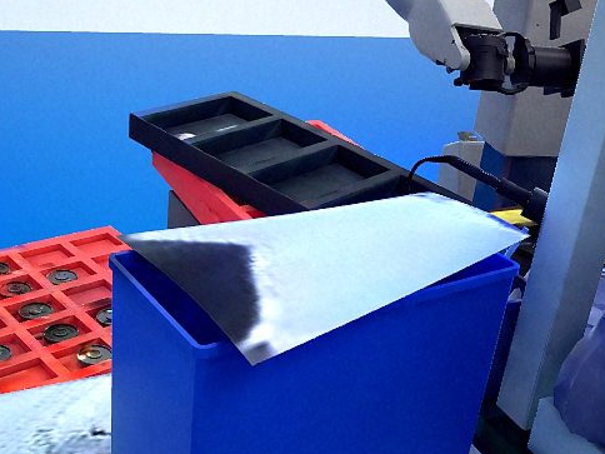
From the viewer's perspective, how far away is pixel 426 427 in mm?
705

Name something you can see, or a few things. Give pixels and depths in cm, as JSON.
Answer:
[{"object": "black parts tray", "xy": [286, 173], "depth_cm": 128.4}]

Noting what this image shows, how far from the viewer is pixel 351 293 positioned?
583 millimetres

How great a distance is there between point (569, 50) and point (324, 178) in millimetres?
406

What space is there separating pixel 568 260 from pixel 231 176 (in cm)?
62.2

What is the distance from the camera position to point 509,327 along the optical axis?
2.597ft

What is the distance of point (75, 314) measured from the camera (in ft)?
3.632

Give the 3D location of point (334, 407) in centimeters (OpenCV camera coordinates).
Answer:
(2.4, 13.4, 62.2)

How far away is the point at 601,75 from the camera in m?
0.665

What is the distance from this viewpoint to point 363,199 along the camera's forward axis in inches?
48.55

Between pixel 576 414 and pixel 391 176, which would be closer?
pixel 576 414

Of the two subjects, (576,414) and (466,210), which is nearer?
(576,414)

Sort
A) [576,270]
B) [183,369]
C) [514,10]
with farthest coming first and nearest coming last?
[514,10]
[576,270]
[183,369]

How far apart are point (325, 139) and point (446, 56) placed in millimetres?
279

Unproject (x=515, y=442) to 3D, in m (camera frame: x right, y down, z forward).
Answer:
(0.196, 0.198, 0.769)

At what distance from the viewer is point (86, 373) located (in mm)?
989

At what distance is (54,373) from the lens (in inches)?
38.78

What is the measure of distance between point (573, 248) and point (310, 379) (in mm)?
267
